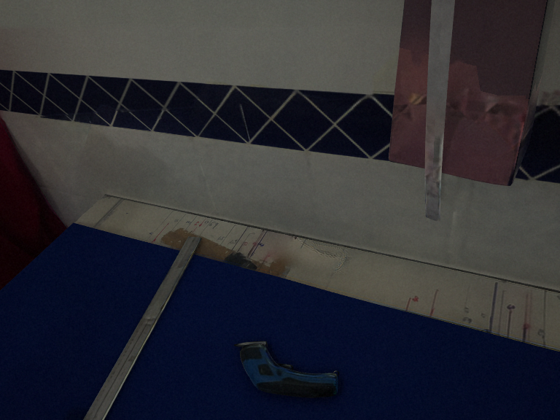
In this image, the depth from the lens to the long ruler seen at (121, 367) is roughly 85.7 cm.
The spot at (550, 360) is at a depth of 73.6 cm.
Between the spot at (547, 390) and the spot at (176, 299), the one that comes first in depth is the spot at (547, 390).
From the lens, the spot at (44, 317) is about 99.8 cm away.
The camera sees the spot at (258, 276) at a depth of 98.3 cm.
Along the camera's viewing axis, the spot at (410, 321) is 83.5 cm out.
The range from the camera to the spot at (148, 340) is 90.3 cm.
